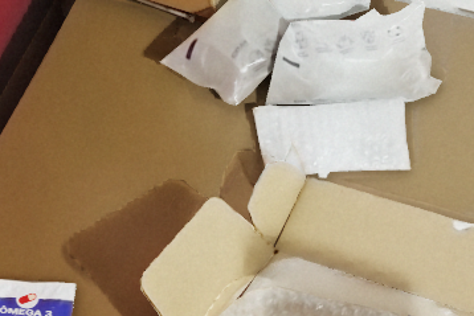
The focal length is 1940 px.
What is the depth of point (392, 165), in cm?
184.0
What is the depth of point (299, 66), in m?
1.858
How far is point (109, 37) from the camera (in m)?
1.979
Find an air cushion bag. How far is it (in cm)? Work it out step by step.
Position in the image: (317, 49)
Opposite edges: (271, 75), (426, 48)
Size in the image = √((426 − 271)² + (75 − 48)²) = 157 px
True size ≈ 15.0 cm
Depth = focal length × true size ÷ size in the image = 1940 × 15.0 ÷ 157 = 185.4 cm
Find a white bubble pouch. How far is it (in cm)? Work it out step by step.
Position in the image: (347, 136)
Opposite edges: (259, 143), (406, 135)
Size in the image = √((406 − 259)² + (143 − 135)²) = 147 px
True size ≈ 14.0 cm
Depth = focal length × true size ÷ size in the image = 1940 × 14.0 ÷ 147 = 184.8 cm
